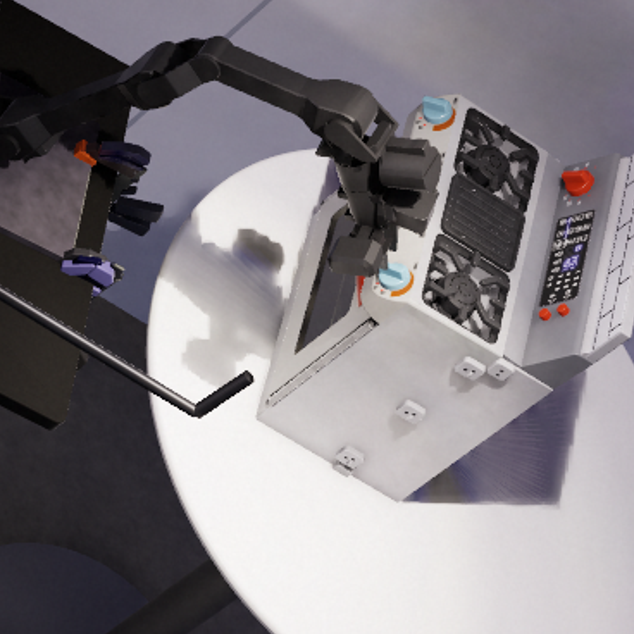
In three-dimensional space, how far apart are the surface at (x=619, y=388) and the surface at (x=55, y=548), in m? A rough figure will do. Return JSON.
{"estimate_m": 1.1}
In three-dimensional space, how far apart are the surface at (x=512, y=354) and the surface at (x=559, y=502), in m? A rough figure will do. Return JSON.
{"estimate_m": 0.5}
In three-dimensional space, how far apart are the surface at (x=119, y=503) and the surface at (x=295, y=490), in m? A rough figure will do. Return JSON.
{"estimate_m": 1.2}
